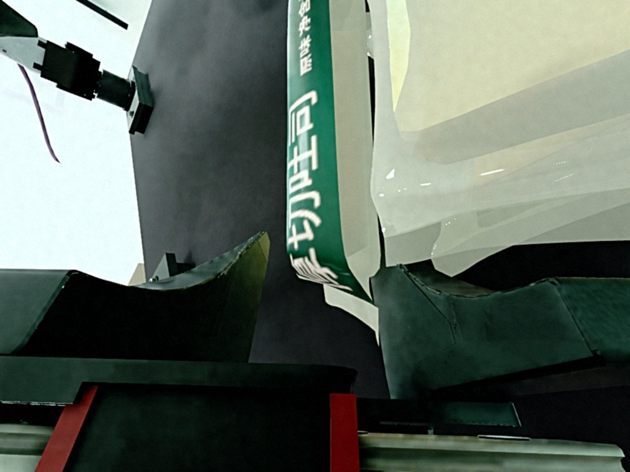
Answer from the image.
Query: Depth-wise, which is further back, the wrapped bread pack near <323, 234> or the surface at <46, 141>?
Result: The surface at <46, 141>
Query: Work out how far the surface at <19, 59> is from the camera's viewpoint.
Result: ~47.1 cm
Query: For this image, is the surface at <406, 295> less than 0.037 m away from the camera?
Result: No
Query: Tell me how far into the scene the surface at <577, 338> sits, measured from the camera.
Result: ~3.1 cm
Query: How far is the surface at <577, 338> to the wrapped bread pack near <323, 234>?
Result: ~5.8 cm
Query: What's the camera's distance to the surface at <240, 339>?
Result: ~11.0 cm
